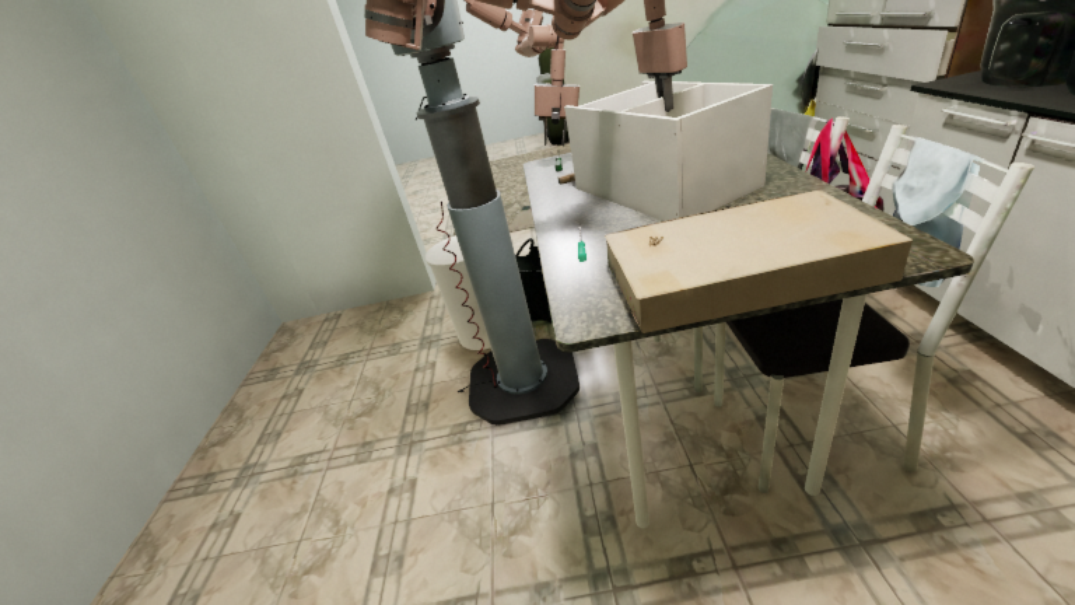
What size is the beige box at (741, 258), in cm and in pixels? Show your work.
Physical size ≈ 47.3 cm
Edges: (618, 284), (891, 228)
Apparent size = √((891 - 618)² + (284 - 228)²) = 279 px
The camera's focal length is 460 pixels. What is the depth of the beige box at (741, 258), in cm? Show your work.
Distance = focal length × physical size / apparent size = 460 × 47.3 / 279 = 78.0 cm
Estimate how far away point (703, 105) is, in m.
1.258
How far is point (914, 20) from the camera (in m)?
1.628
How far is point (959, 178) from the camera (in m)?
0.990
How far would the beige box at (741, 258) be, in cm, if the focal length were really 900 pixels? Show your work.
Distance = focal length × physical size / apparent size = 900 × 47.3 / 279 = 152.6 cm
